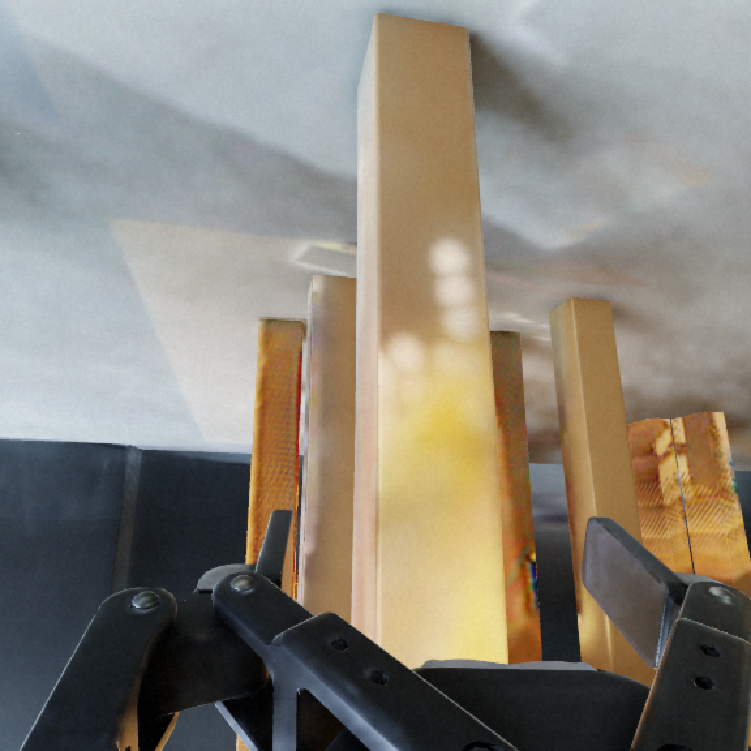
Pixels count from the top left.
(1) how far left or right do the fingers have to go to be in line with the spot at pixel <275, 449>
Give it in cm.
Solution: left 10
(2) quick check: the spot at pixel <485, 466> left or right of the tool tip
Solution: right
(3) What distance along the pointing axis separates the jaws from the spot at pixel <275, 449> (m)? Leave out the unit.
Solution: 0.36
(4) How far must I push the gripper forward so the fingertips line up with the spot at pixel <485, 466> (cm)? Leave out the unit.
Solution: 1
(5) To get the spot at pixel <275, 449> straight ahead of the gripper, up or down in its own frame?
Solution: down
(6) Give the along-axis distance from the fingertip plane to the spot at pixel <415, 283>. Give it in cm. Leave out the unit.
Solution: 4
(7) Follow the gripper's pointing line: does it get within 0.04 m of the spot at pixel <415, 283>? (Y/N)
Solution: N
